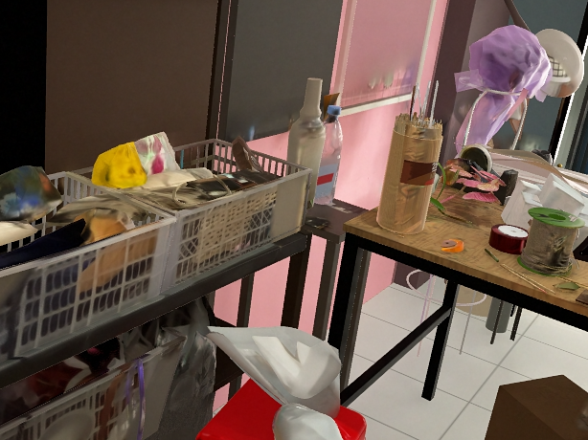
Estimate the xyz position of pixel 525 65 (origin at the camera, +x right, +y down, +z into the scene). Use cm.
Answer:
(68.1, -45.5, 217.8)

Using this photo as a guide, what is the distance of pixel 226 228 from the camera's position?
1.38 meters

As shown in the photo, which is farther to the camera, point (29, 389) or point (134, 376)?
point (134, 376)

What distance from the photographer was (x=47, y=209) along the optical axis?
1.23 m

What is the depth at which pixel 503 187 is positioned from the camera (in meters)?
1.73

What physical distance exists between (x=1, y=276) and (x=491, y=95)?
5.670 ft

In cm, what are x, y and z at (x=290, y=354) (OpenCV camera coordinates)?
(-0.6, 24.9, 137.1)

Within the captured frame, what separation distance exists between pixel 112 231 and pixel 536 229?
76.6cm

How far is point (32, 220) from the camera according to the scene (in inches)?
47.71

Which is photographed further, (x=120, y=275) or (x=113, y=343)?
(x=113, y=343)

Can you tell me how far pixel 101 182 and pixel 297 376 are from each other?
1.608 feet

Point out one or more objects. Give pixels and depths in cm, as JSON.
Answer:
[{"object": "purple wrapped bouquet", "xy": [500, 58], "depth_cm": 219.5}, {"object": "basket", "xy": [122, 256], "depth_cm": 114.8}, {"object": "pink orchid spray", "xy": [481, 197], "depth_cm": 157.6}, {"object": "wire spool", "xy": [554, 238], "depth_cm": 135.7}]

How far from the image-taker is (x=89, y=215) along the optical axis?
116.6 centimetres

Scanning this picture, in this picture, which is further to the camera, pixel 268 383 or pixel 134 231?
pixel 268 383

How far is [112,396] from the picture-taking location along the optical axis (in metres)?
1.23

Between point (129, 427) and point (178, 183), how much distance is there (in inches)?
18.17

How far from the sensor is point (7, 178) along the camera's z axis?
1.16m

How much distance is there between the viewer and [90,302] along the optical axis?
1.12m
